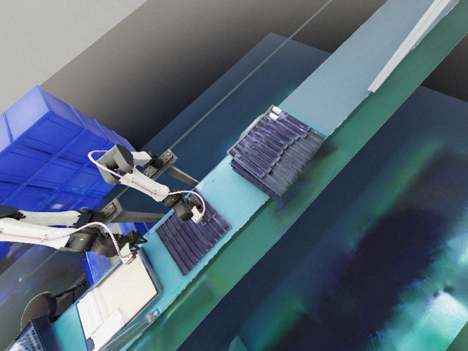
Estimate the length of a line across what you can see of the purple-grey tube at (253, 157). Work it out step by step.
Physical size ~ 17.9 cm
Edge pixels: (242, 149), (269, 170)
Apparent size = sqrt((269 - 242)**2 + (170 - 149)**2) = 34 px
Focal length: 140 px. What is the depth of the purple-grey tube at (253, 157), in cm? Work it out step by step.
Depth = focal length * physical size / apparent size = 140 * 17.9 / 34 = 73.7 cm
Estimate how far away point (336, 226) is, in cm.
143.4
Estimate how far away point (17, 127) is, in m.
1.283
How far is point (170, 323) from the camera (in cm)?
82.5
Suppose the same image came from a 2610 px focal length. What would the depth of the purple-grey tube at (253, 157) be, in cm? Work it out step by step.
Depth = focal length * physical size / apparent size = 2610 * 17.9 / 34 = 1374.1 cm
